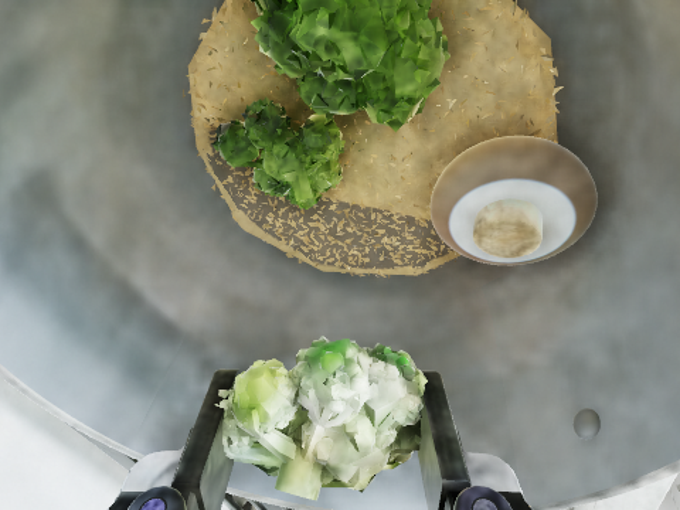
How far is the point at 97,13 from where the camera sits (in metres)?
0.130

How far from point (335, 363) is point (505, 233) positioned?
3.27 inches

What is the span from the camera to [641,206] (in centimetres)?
14.7

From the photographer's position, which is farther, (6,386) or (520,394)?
(6,386)

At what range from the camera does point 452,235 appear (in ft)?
0.574

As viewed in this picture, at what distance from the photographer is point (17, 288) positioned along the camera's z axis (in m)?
0.133

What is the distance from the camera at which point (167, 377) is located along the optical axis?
0.178m

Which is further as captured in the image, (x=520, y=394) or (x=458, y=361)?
(x=458, y=361)

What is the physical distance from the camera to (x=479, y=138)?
17.2 centimetres

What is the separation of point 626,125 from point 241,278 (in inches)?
6.83

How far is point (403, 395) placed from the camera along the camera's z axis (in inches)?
4.64

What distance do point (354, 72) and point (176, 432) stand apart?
0.469 feet

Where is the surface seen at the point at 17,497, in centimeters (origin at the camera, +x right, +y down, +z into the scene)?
(-31.5, 23.7, 44.2)

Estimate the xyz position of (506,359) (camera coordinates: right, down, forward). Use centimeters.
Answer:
(7.0, 4.4, 18.8)

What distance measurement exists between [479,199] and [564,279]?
5.7cm

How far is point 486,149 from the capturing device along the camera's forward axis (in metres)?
0.152

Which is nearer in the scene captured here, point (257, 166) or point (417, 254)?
point (257, 166)
